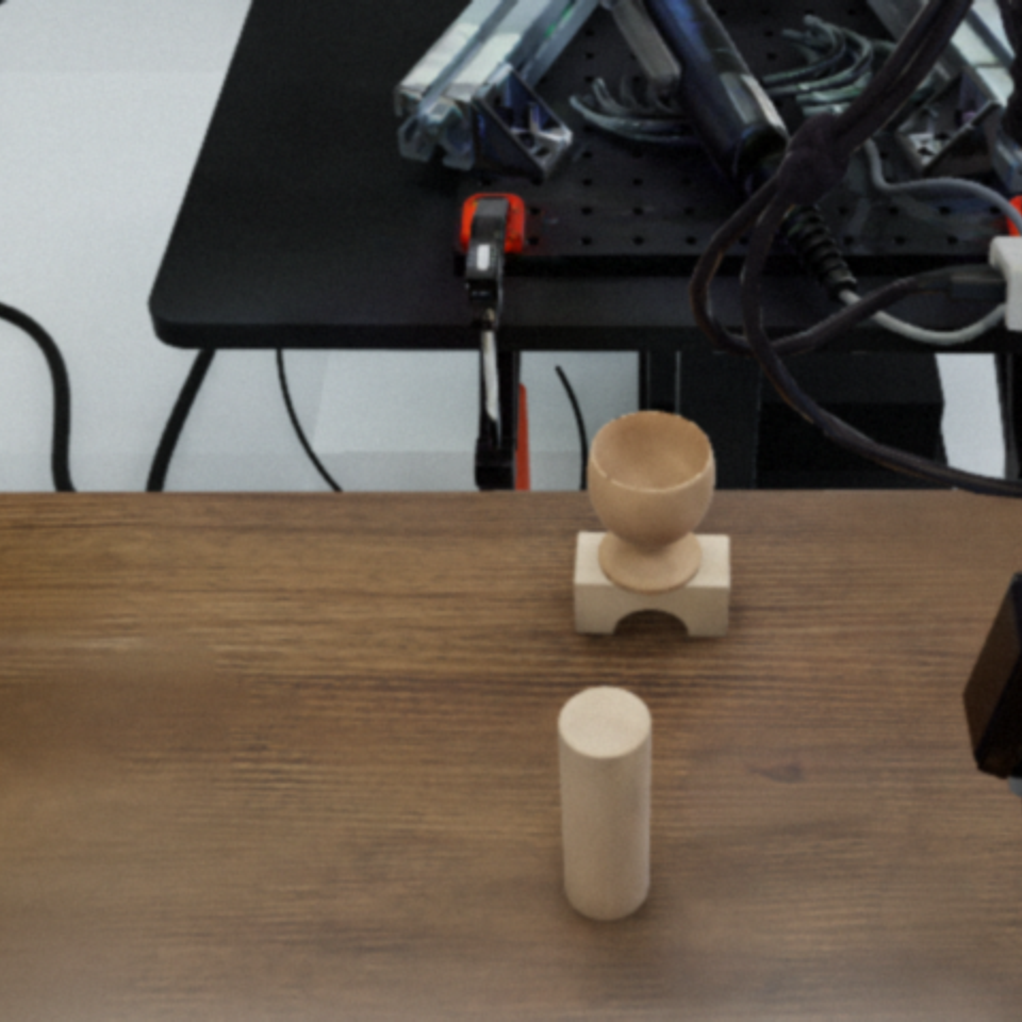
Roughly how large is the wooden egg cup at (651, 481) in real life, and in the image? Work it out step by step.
Real size ≈ 7.1 cm
Edges: (651, 411), (651, 595)
Apparent size = 595 - 411 = 184 px
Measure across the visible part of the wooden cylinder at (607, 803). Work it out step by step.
Real size ≈ 2.8 cm
Edges: (562, 803), (648, 803)
Apparent size = 648 - 562 = 86 px
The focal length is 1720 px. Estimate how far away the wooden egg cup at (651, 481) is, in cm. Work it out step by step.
Depth = focal length · real size / apparent size = 1720 · 7.1 / 184 = 66.4 cm
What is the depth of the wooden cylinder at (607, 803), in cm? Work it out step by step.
Depth = focal length · real size / apparent size = 1720 · 2.8 / 86 = 56.0 cm
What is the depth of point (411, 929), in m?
0.592
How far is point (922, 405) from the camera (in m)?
1.595
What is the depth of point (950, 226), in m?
0.847
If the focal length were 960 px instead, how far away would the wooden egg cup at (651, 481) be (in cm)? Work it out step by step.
Depth = focal length · real size / apparent size = 960 · 7.1 / 184 = 37.0 cm
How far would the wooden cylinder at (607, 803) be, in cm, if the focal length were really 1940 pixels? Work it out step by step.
Depth = focal length · real size / apparent size = 1940 · 2.8 / 86 = 63.2 cm
